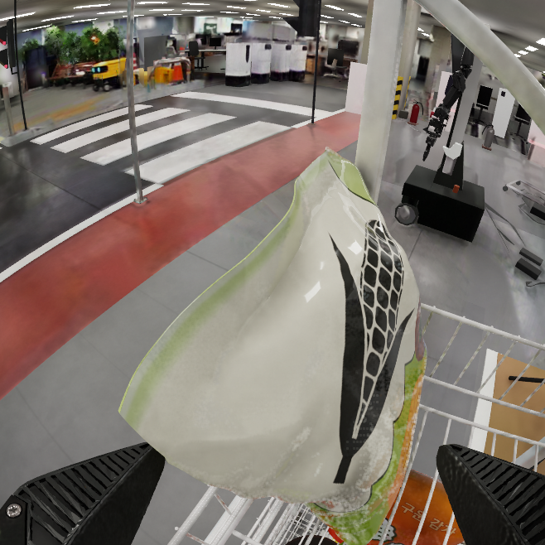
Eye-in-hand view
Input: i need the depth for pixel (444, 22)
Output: Roughly 4.7in from the viewpoint.
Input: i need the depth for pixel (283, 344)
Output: Roughly 3.7in from the viewpoint.
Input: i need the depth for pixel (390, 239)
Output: Roughly 6.4in from the viewpoint.
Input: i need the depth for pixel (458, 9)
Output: Roughly 4.4in from the viewpoint.
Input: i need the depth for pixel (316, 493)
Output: Roughly 3.8in from the viewpoint.
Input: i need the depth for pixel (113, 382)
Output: Roughly 49.1in from the viewpoint.
